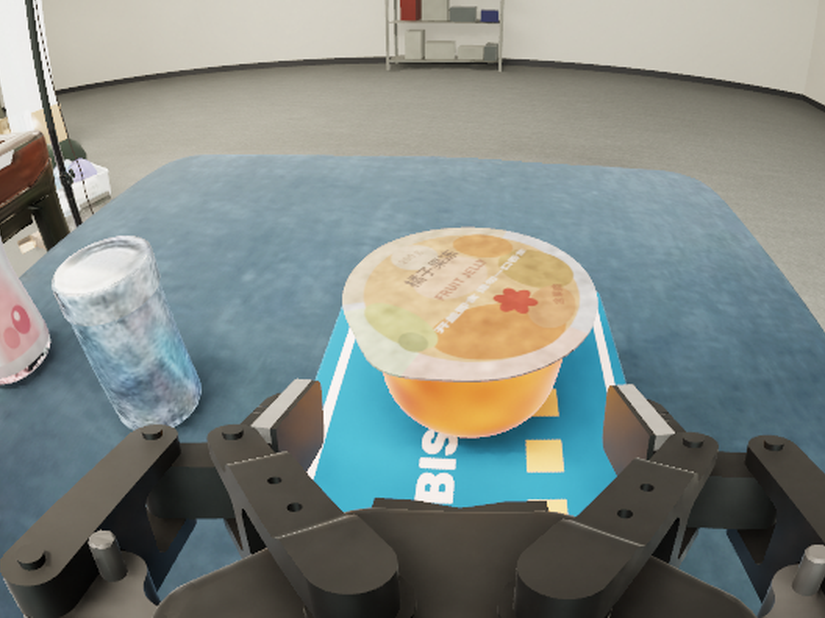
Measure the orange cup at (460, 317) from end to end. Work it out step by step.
Actual span ≈ 8.5 cm
Endpoints: (365, 255), (555, 379)
Span in pixels = √((555 - 365)² + (379 - 255)²) = 227 px
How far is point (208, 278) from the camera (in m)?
0.36
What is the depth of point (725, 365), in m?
0.28
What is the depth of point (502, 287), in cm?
17.3
